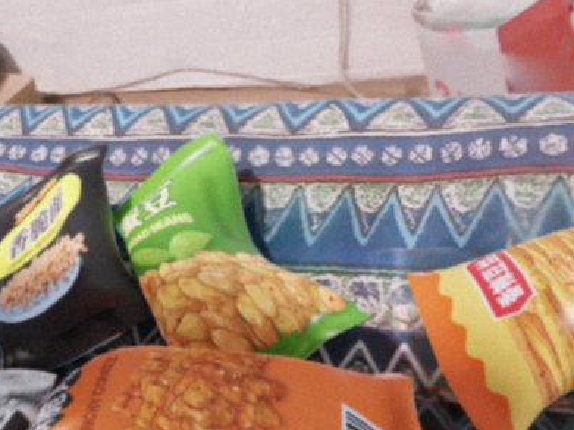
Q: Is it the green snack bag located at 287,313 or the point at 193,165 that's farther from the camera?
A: the point at 193,165
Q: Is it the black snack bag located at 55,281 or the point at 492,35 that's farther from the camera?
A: the point at 492,35
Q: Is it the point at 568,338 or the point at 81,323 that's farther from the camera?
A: the point at 81,323
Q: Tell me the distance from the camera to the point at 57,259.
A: 29.0 cm
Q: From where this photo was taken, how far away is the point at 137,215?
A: 30.1 cm
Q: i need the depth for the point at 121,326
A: 29.4 cm
